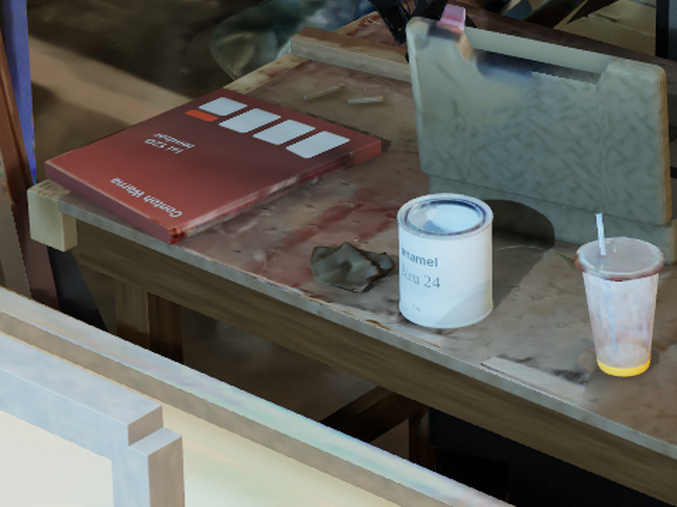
Q1. Along the viewing direction, how far away is the clear plastic cup at column 617, row 292? Give it in meters.
A1. 3.82 metres

Q2. Compute the depth of the white paint can at column 464, row 223 in camera coordinates. Give it in meters.
A2. 4.05 metres

Q3. What's the depth of the red catalog book at column 148, row 159 in this frame? Give it in meters.
A3. 4.35 metres

Q4. Estimate how far the red catalog book at column 148, row 159 lies from the clear plastic cup at column 617, row 292 in the physical scene. Give it in meters.
A4. 0.78 metres

Q5. How far from the camera would you say pixel column 573, row 503 is? Give it in meters.
A5. 4.73 metres

